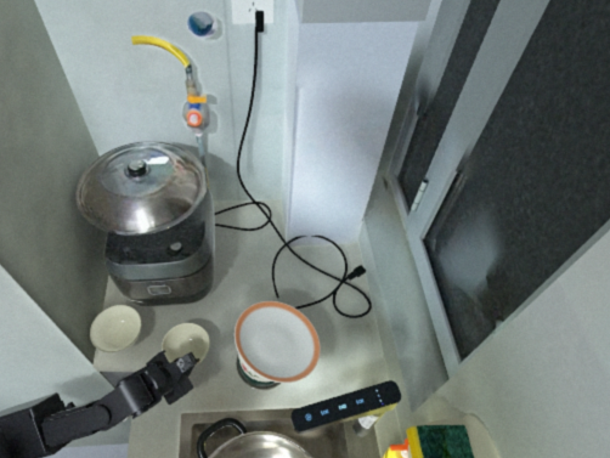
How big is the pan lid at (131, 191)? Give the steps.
True size ≈ 30.1 cm
Edges: (79, 209), (204, 167)
Size in the image = √((204 − 79)² + (209 − 167)²) = 132 px
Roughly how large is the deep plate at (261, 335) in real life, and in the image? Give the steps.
True size ≈ 19.6 cm
Edges: (245, 309), (309, 374)
Size in the image = √((309 − 245)² + (374 − 309)²) = 91 px
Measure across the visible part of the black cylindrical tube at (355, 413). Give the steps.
True size ≈ 18.6 cm
Edges: (296, 432), (399, 401)
Size in the image = √((399 − 296)² + (432 − 401)²) = 108 px
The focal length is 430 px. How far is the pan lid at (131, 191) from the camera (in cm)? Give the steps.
Distance from the camera = focal length × true size / size in the image = 430 × 30.1 / 132 = 98.1 cm
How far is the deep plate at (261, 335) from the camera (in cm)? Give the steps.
Distance from the camera = focal length × true size / size in the image = 430 × 19.6 / 91 = 92.6 cm
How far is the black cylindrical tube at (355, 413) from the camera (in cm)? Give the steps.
Distance from the camera = focal length × true size / size in the image = 430 × 18.6 / 108 = 74.1 cm
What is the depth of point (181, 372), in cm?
85.6
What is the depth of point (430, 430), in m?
0.616
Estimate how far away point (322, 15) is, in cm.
72.8
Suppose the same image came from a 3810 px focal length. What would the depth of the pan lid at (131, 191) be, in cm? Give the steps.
Distance from the camera = focal length × true size / size in the image = 3810 × 30.1 / 132 = 868.8 cm
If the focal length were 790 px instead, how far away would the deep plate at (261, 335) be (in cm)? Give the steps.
Distance from the camera = focal length × true size / size in the image = 790 × 19.6 / 91 = 170.2 cm
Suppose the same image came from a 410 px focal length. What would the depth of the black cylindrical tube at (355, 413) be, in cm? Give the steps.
Distance from the camera = focal length × true size / size in the image = 410 × 18.6 / 108 = 70.6 cm
